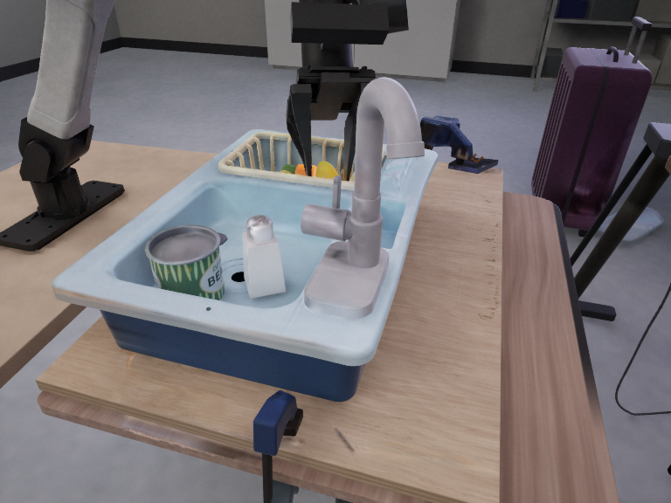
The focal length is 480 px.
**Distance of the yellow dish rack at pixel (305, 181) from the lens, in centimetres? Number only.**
54.1

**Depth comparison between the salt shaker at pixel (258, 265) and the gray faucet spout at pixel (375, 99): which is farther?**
salt shaker

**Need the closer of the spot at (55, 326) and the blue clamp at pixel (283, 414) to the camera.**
blue clamp at pixel (283, 414)

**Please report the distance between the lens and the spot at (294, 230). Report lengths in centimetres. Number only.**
55.7

